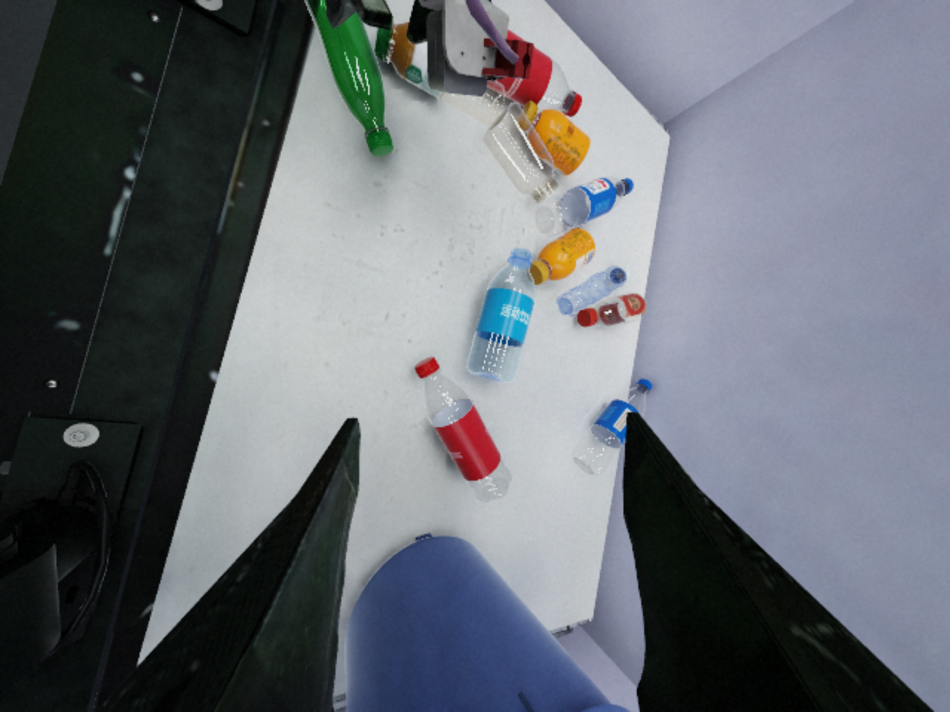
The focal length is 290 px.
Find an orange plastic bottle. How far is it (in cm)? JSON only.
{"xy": [579, 241], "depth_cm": 47.1}
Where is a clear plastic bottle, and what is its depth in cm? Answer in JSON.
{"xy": [609, 439], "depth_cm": 53.3}
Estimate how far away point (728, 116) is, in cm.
59.1
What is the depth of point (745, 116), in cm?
56.3
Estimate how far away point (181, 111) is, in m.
0.290
